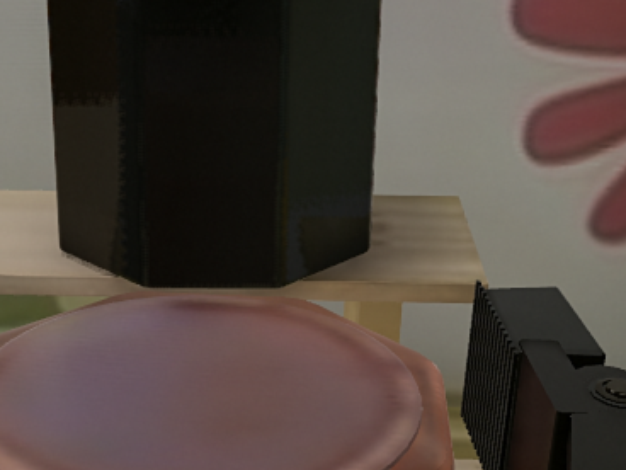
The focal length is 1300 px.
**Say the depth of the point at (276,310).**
20.3 cm

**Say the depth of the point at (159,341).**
19.2 cm

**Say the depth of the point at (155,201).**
26.4 cm

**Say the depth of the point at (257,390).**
17.9 cm

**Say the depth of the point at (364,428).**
17.1 cm

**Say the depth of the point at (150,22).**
25.0 cm

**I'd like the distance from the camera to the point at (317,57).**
26.2 cm

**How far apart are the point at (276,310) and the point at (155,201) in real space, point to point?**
6.9 cm

